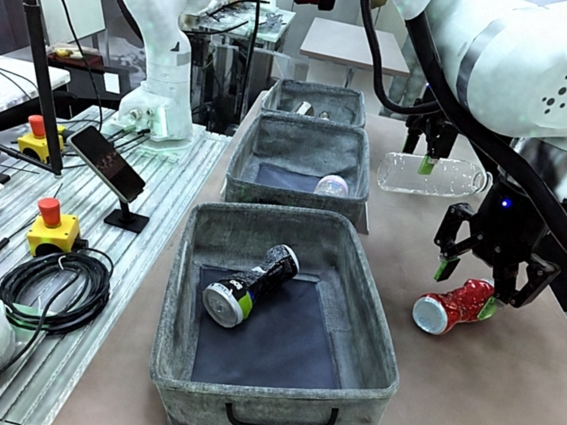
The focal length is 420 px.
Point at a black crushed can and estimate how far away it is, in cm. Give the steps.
Position in the image: (259, 282)
Edges: (209, 313), (297, 261)
Span in pixels = sqrt((297 - 209)^2 + (313 - 261)^2) = 102 px
Real span: about 12.9 cm
Depth = focal length * real span / span in pixels = 420 * 12.9 / 102 = 53.1 cm
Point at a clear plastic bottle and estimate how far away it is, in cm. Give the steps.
Position in the image: (447, 176)
Edges: (377, 170), (492, 182)
Span in pixels = sqrt((492 - 377)^2 + (182 - 170)^2) = 116 px
Real span: about 23.9 cm
Depth = focal length * real span / span in pixels = 420 * 23.9 / 116 = 86.5 cm
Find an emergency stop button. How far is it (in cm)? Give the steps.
Position in the image: (65, 237)
Edges: (30, 229), (78, 221)
Span in pixels = sqrt((78 - 30)^2 + (229 - 221)^2) = 49 px
Real span: about 8.3 cm
Depth = focal length * real span / span in pixels = 420 * 8.3 / 49 = 71.1 cm
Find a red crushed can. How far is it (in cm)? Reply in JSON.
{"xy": [453, 311], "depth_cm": 52.2}
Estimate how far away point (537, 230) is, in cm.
44.6
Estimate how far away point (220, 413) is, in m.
0.373
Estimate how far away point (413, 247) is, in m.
0.711
